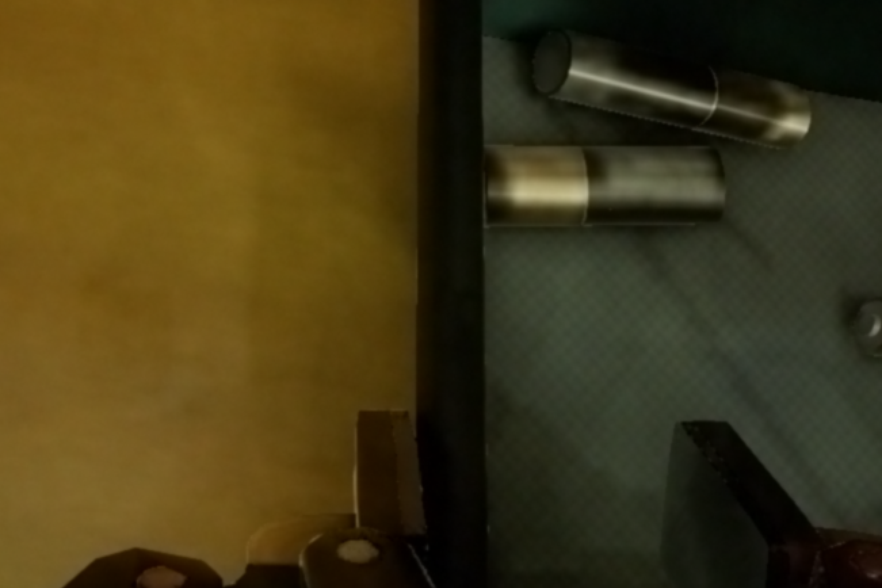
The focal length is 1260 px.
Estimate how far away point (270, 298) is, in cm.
21.4
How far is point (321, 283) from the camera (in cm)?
21.7
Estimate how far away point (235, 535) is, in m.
0.201
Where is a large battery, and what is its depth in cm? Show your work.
Location: (687, 171)
Edges: (604, 146), (604, 224)
Span in the image = 224 − 146 = 78 px
Physical span ≈ 1.4 cm
Depth = focal length × physical span / span in the image = 1260 × 1.4 / 78 = 22.6 cm
